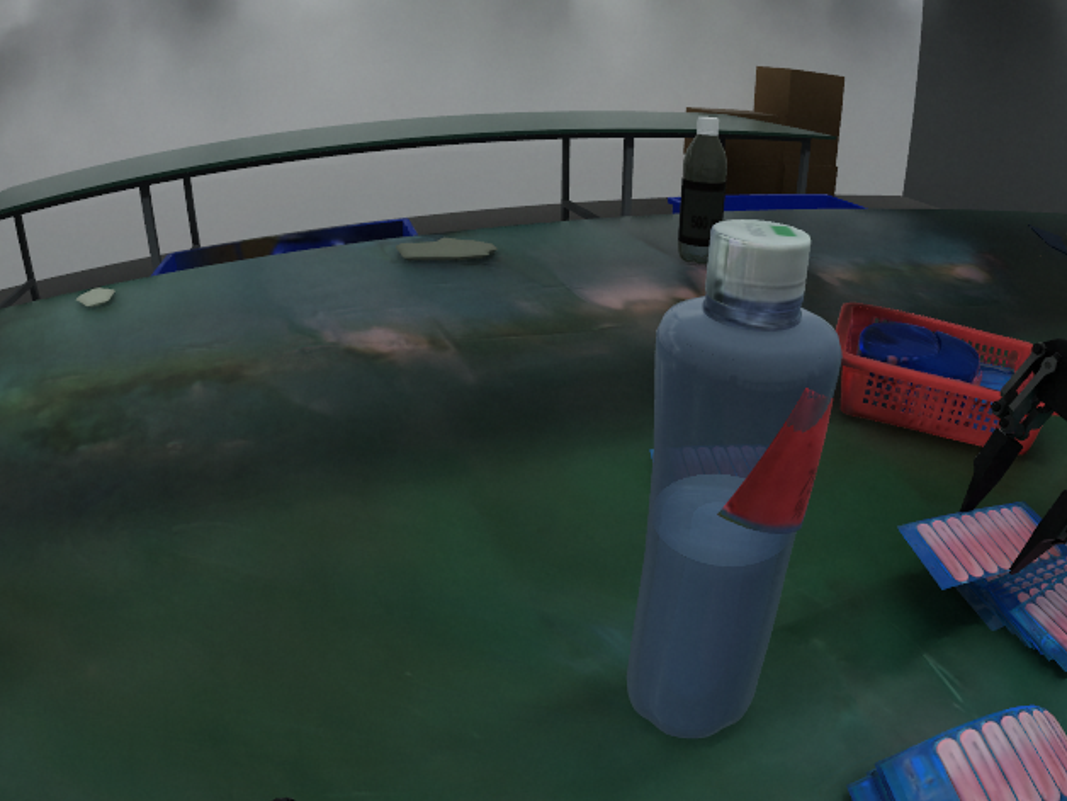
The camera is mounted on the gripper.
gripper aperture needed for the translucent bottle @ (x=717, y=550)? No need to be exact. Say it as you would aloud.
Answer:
Six centimetres
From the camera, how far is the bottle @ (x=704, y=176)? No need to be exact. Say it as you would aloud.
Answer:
Eighty-seven centimetres
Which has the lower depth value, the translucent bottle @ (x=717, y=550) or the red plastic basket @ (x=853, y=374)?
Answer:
The translucent bottle
